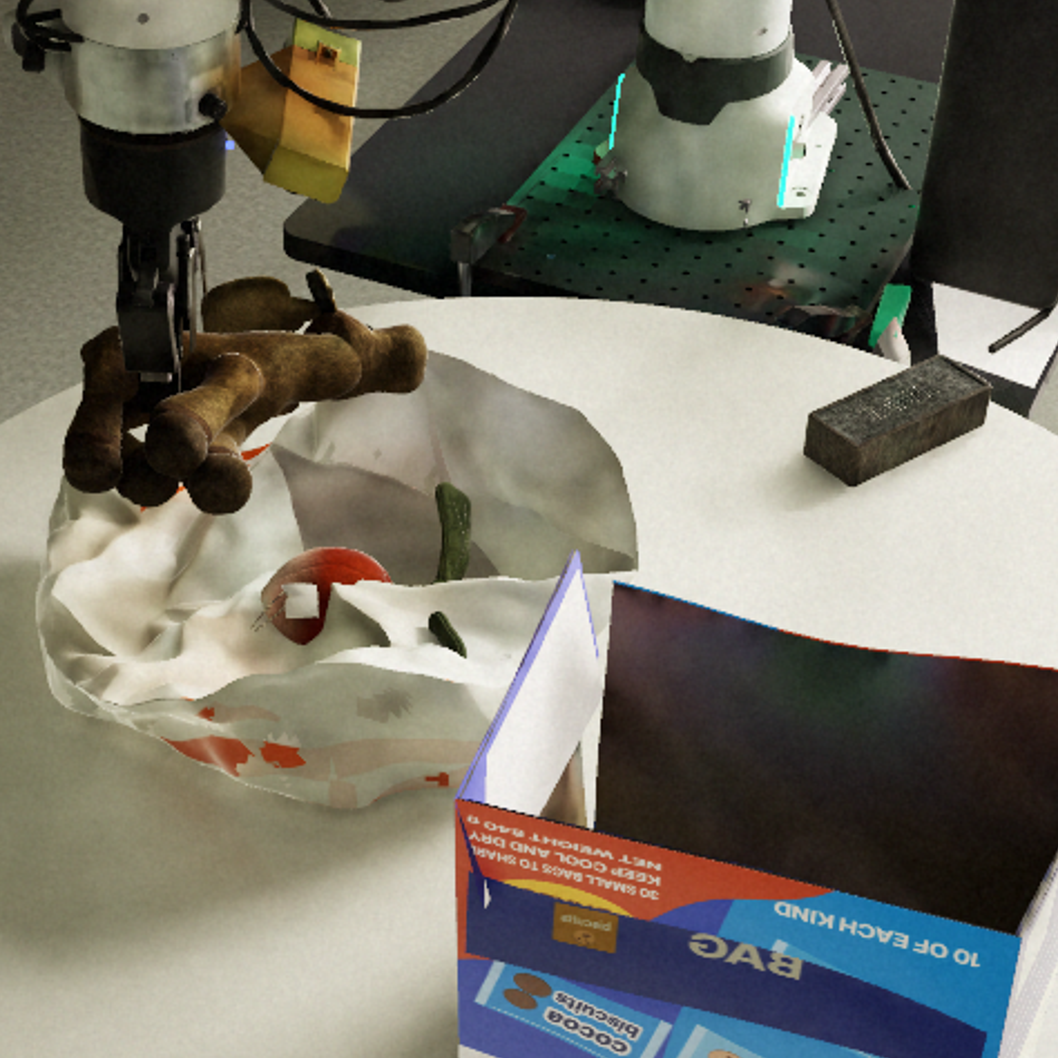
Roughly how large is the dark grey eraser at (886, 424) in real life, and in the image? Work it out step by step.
Real size ~ 13.4 cm
Opposite edges: (810, 459), (986, 380)
Apparent size = sqrt((986 - 810)**2 + (459 - 380)**2) = 193 px
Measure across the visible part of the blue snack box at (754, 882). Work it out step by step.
Real size ~ 26.4 cm
Opposite edges: (458, 790), (1055, 977)
Apparent size = sqrt((1055 - 458)**2 + (977 - 790)**2) = 626 px
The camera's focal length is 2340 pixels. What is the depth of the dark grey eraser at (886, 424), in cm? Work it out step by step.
Depth = focal length * real size / apparent size = 2340 * 13.4 / 193 = 162.5 cm
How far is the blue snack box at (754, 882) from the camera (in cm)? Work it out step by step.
Depth = focal length * real size / apparent size = 2340 * 26.4 / 626 = 98.7 cm
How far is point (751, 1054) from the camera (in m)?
1.006
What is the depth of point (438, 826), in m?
1.256
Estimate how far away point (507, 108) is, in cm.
201.2
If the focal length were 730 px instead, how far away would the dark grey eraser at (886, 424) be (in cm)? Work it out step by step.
Depth = focal length * real size / apparent size = 730 * 13.4 / 193 = 50.7 cm
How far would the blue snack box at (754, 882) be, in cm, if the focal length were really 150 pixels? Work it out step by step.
Depth = focal length * real size / apparent size = 150 * 26.4 / 626 = 6.3 cm
